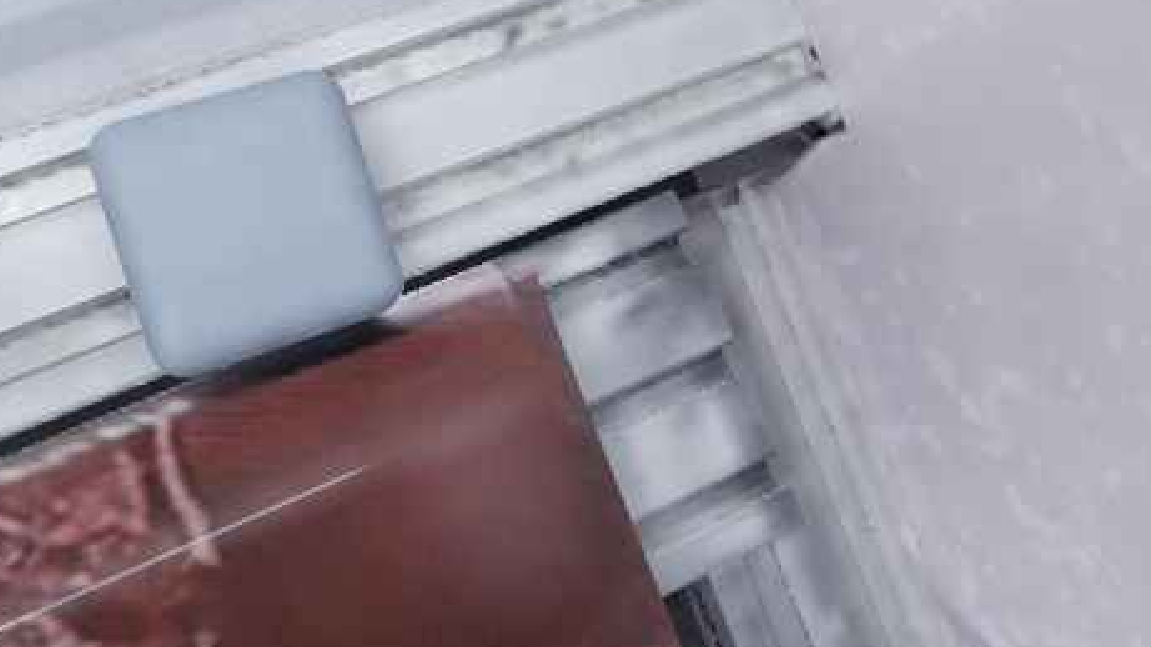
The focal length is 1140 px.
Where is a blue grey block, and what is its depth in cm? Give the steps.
Pixel: (230, 266)
Endpoints: (119, 259), (371, 177)
Size in the image = √((371 - 119)² + (259 - 177)²) = 265 px
Real size ≈ 5.1 cm
Depth = focal length · real size / size in the image = 1140 · 5.1 / 265 = 21.9 cm
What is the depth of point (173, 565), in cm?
23.6
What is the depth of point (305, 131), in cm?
22.4
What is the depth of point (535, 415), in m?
0.257
